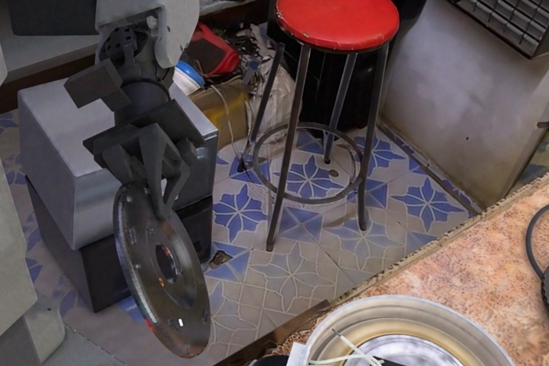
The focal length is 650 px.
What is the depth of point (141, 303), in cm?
49.2
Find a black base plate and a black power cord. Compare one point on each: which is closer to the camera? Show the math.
Black base plate: pixel (176, 309), depth ~ 54.0 cm
Black power cord: pixel (545, 208), depth ~ 84.9 cm
Comparison: 54.0 < 84.9
Answer: black base plate
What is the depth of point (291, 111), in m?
1.75
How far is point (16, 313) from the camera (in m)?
1.00
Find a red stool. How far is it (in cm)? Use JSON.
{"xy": [354, 32], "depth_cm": 159.4}
